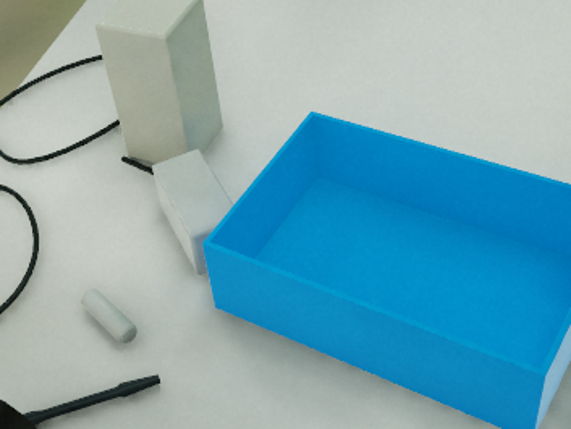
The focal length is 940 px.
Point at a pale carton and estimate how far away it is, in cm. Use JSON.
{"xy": [164, 52], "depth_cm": 68.7}
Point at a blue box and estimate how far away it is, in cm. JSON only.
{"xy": [439, 243], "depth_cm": 66.9}
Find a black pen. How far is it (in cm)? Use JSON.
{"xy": [110, 394], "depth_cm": 61.9}
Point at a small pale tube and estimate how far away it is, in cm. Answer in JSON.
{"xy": [125, 331], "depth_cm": 64.5}
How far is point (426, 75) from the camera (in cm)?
81.0
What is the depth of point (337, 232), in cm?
69.2
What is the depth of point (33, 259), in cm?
72.2
